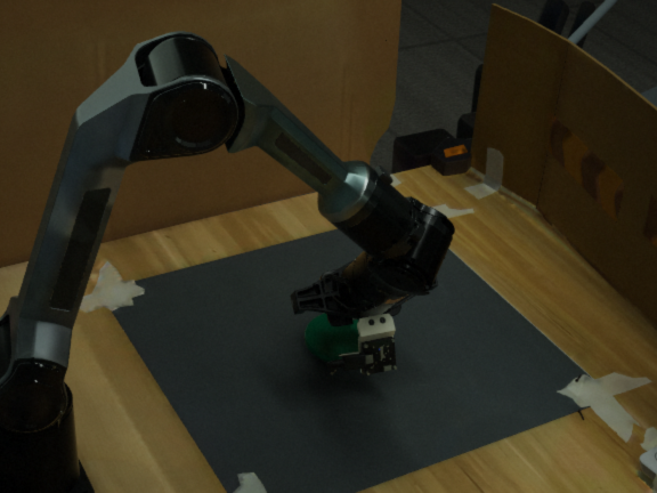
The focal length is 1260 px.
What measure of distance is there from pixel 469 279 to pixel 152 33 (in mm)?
444

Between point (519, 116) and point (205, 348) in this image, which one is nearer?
point (205, 348)

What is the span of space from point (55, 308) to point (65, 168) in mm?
125

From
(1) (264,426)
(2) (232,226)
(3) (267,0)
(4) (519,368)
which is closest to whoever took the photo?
(1) (264,426)

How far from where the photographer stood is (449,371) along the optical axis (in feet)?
4.211

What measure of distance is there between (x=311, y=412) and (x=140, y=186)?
1.252 ft

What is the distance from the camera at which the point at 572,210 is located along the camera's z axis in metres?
1.479

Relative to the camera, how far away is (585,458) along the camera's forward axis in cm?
118.1

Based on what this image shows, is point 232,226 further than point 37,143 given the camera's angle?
Yes

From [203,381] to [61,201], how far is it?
1.127 ft

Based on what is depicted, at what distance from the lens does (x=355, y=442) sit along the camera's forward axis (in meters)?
1.188

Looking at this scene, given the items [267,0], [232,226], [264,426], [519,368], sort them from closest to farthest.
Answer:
1. [264,426]
2. [519,368]
3. [267,0]
4. [232,226]

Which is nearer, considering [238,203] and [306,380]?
[306,380]

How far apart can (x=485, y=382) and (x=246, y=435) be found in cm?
25.1

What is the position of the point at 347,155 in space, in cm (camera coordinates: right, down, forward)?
(2.4, -11.3, 157.9)

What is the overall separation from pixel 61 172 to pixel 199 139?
116mm

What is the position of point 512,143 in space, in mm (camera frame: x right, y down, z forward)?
(228, -128, 1561)

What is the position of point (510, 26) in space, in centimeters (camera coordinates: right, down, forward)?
(21.7, -26.1, 150.3)

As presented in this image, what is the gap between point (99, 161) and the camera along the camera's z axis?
949 millimetres

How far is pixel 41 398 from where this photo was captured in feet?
3.363

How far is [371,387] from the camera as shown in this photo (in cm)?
125.7

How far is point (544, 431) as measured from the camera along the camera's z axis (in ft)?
3.973

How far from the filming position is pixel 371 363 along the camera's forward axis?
121.5 cm
